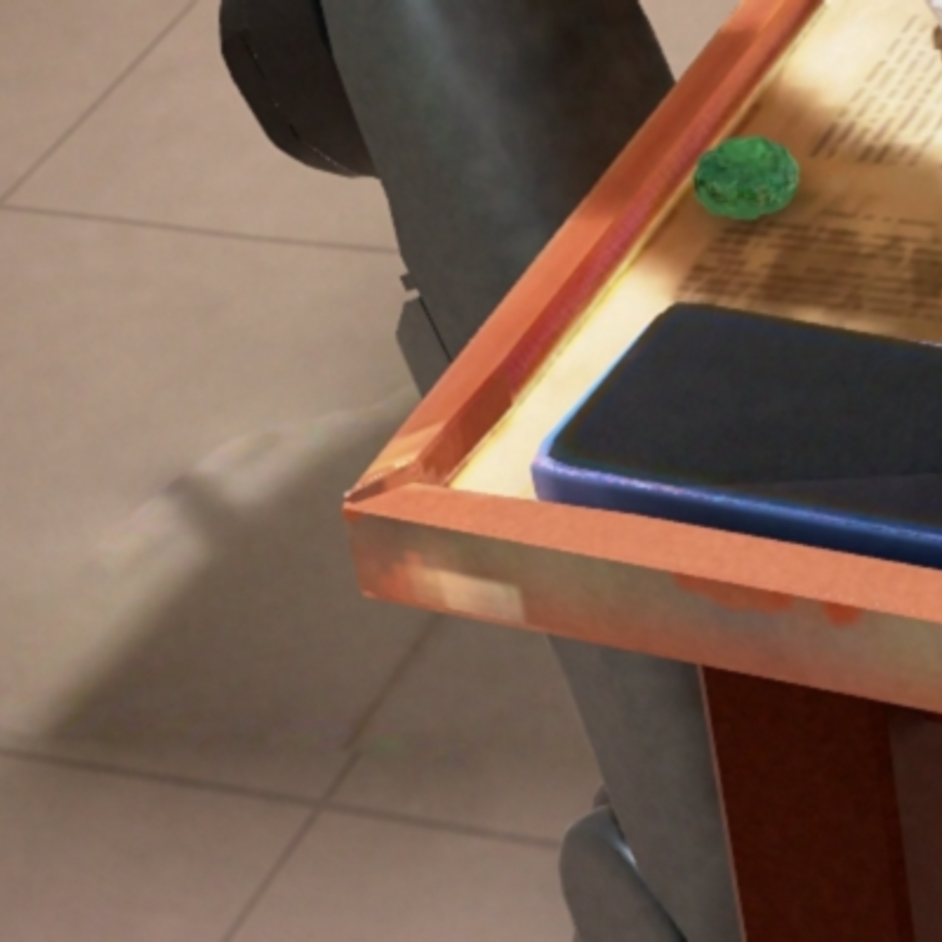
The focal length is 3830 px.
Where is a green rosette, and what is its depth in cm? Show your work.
Position in the image: (728, 182)
Endpoints: (692, 177), (797, 177)
Span in pixels = 797 - 692 = 105 px
True span ≈ 2.5 cm
Depth = focal length × true span / span in pixels = 3830 × 2.5 / 105 = 91.2 cm
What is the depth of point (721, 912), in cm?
121.1
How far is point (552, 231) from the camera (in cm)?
112.1
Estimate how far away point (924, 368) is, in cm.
84.9
